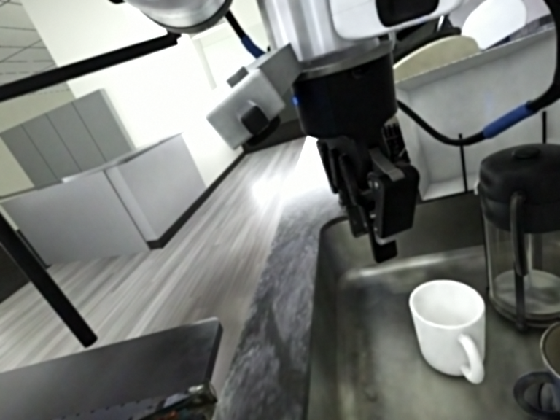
* **farther one between the spot at (507, 182) and the spot at (265, 255):** the spot at (265, 255)
* **depth reading for the white mug located at (451, 347):** 36 centimetres
* **distance between the white mug located at (451, 347) and the spot at (514, 44):** 38 centimetres
* **estimated 3D distance, the spot at (450, 407) to the spot at (455, 82):** 42 centimetres
* **the spot at (429, 320) z-depth:** 43 centimetres
